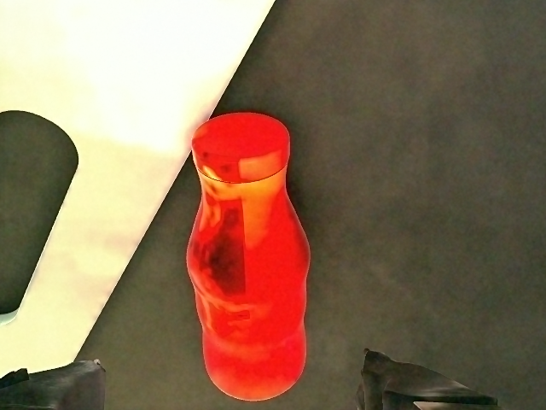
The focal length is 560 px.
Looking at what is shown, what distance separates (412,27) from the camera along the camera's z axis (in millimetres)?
119

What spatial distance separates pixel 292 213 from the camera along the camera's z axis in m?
0.129

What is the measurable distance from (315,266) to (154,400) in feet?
0.293

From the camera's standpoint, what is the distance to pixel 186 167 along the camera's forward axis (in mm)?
142

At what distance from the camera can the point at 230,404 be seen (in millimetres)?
209

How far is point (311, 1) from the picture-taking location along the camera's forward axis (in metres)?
0.116

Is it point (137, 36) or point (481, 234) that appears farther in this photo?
point (481, 234)

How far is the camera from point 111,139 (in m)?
0.128

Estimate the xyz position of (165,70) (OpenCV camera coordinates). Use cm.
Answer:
(-2.3, -2.8, 11.8)

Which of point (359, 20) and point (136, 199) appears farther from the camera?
point (136, 199)

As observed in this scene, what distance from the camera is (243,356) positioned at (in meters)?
0.141

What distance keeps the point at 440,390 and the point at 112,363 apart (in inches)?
5.47

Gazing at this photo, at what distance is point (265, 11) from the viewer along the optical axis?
11.0 centimetres

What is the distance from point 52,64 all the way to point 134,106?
1.8 cm

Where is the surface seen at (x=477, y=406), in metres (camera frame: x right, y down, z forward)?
(0.028, 0.028, 0.078)

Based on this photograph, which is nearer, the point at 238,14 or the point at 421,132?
the point at 238,14

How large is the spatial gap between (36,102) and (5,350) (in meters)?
0.093
